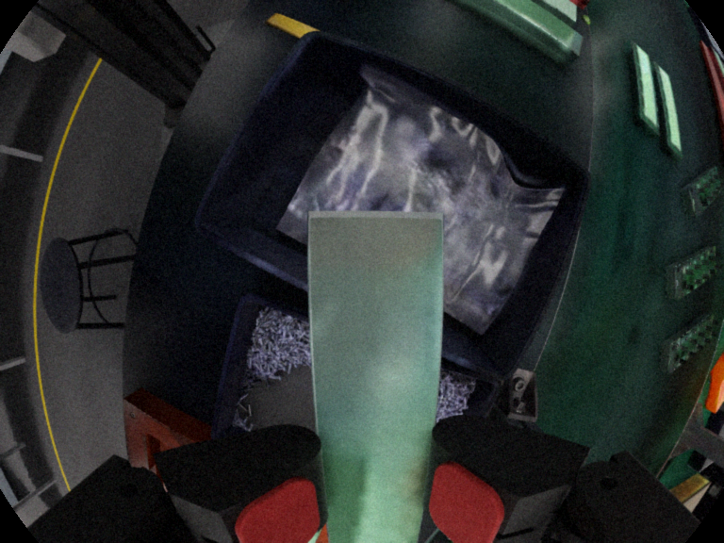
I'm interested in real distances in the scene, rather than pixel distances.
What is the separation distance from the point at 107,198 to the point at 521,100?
63.02 inches

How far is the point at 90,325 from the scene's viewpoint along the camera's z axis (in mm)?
649

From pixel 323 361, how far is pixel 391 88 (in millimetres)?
195

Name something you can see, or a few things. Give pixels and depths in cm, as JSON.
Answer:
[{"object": "green circuit board", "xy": [686, 275], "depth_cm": 20.4}, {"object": "stool", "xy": [70, 307], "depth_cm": 55.4}]

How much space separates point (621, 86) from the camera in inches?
8.41

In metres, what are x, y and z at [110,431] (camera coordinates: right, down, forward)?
(-1.491, 0.948, 1.078)

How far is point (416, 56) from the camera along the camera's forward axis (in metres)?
0.220

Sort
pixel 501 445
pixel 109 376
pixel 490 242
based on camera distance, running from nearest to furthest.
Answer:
pixel 501 445
pixel 490 242
pixel 109 376

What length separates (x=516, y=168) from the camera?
0.670 feet

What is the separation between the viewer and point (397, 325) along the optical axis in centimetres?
8.9

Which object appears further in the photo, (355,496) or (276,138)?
(276,138)

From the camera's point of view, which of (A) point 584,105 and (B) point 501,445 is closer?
(B) point 501,445

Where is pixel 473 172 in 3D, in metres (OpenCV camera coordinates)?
(0.080, -0.071, 0.190)

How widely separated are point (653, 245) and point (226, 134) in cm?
48.8

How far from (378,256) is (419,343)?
30 mm

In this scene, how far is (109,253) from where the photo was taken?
3.323 ft

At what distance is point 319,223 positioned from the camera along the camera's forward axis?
85mm

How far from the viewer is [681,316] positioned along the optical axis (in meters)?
0.228
